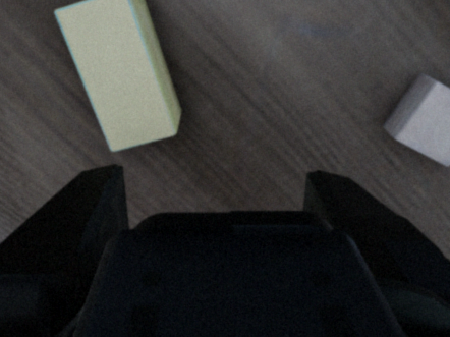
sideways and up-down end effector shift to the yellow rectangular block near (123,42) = Left: 3.3 cm, up: 3.9 cm
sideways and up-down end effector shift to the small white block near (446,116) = Right: 9.9 cm, up: 0.6 cm
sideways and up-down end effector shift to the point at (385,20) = Right: 7.4 cm, up: 4.4 cm
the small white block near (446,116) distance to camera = 17.3 cm
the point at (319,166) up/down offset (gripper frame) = Down: 2.6 cm
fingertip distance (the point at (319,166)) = 9.6 cm
